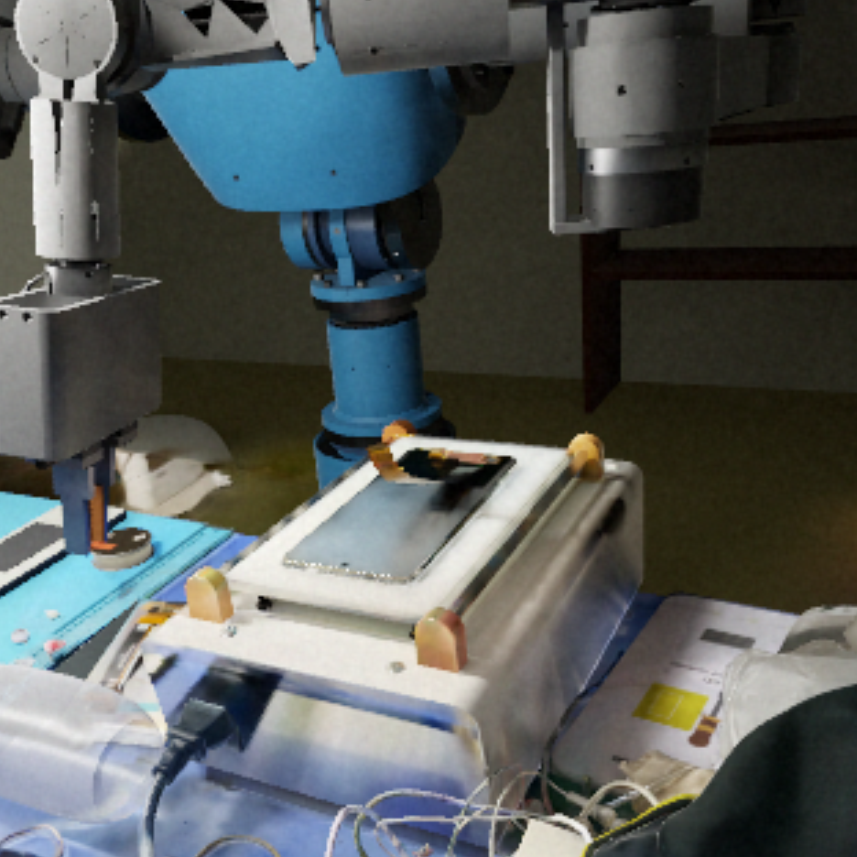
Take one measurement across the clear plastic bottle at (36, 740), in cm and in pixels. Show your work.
True size ≈ 6.7 cm
Endpoints: (16, 801), (59, 673)
Size in the image = √((59 - 16)² + (801 - 673)²) = 135 px
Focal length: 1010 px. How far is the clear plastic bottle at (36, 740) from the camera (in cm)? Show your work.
Distance from the camera = focal length · true size / size in the image = 1010 · 6.7 / 135 = 50.1 cm
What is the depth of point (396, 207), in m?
0.976
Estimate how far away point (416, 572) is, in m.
0.486
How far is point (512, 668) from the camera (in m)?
0.453
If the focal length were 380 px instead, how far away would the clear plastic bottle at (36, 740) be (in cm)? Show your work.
Distance from the camera = focal length · true size / size in the image = 380 · 6.7 / 135 = 18.9 cm
